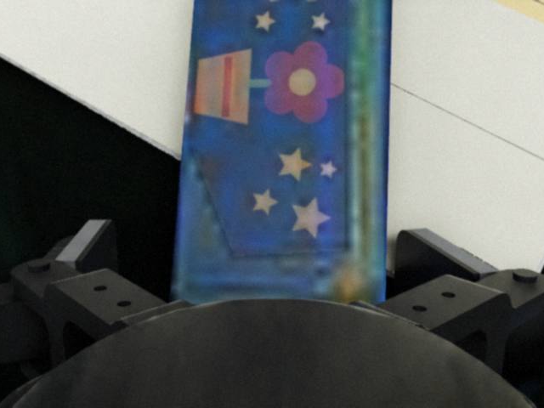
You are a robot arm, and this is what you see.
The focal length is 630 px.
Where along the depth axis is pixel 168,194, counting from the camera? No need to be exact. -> 0.20 meters
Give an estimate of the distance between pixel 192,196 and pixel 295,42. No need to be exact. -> 0.05 meters
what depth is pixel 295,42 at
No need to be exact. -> 0.17 meters
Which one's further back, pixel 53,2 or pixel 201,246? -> pixel 53,2
